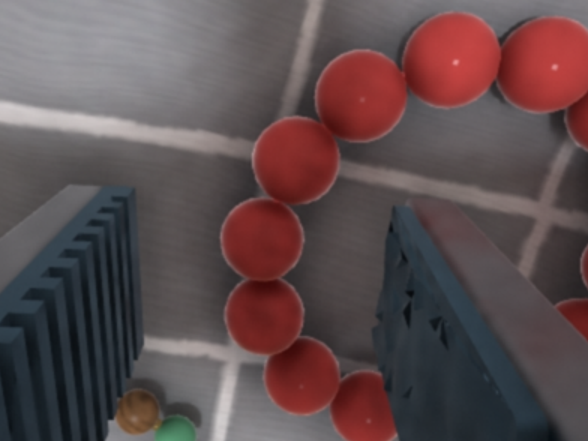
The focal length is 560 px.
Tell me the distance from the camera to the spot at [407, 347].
That's 6.1 cm.
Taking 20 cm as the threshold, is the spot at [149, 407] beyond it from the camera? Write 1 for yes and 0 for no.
0
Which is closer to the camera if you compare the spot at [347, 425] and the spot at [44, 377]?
The spot at [44, 377] is closer.
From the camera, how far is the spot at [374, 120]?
7.9 cm, roughly.
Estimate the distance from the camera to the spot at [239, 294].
I'd estimate 9.0 cm.
